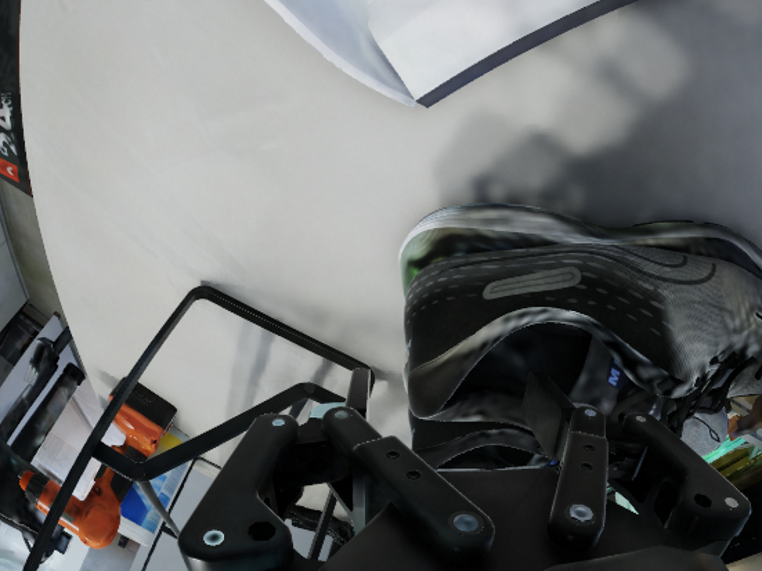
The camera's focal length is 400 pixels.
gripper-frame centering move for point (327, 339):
left 7 cm, then down 3 cm
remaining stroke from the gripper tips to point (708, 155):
1 cm
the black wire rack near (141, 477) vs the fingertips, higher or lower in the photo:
lower
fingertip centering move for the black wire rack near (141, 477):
left 19 cm, then down 9 cm
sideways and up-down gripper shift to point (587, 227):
right 9 cm, then up 7 cm
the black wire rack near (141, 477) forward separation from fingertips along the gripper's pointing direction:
2 cm
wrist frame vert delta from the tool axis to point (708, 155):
up 12 cm
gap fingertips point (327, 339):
18 cm
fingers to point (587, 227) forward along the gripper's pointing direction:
5 cm
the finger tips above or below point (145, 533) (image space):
above
